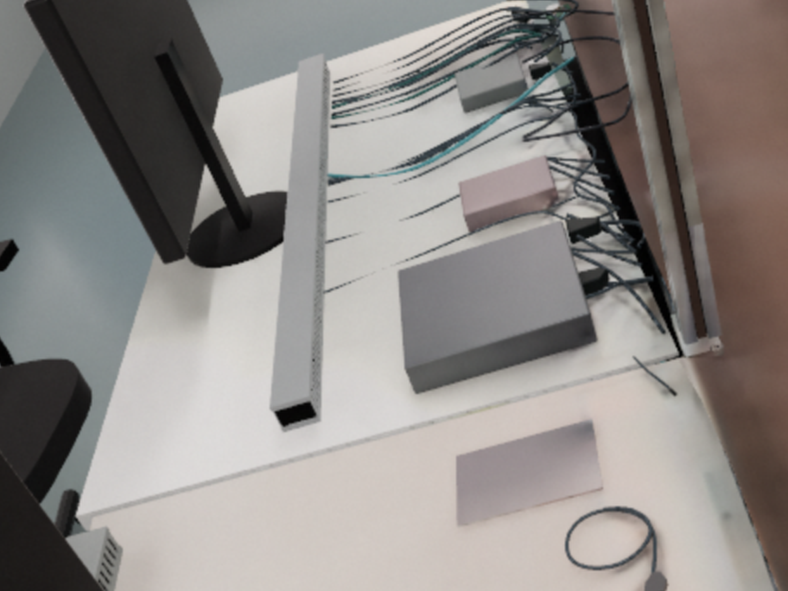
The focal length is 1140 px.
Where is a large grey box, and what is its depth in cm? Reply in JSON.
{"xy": [505, 282], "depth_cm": 137.4}
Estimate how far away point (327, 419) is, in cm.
135.4
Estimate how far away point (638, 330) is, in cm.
129.6
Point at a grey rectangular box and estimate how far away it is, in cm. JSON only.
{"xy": [481, 95], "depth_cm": 183.9}
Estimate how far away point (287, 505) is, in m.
1.26
